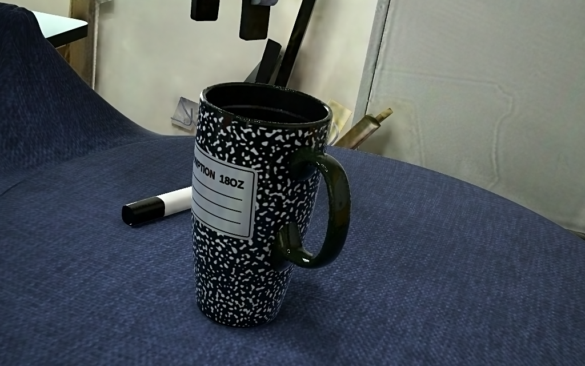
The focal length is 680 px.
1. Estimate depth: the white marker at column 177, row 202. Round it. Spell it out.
Sixty-one centimetres
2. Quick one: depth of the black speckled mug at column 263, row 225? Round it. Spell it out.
Forty-three centimetres
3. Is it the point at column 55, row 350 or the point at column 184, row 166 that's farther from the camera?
The point at column 184, row 166
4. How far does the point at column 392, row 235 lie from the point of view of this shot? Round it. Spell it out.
Sixty-five centimetres
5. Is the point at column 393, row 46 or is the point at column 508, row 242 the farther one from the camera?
The point at column 393, row 46
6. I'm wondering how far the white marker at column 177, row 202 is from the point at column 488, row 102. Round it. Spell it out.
Ninety-four centimetres
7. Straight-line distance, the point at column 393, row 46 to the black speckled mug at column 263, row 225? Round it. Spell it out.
One hundred two centimetres
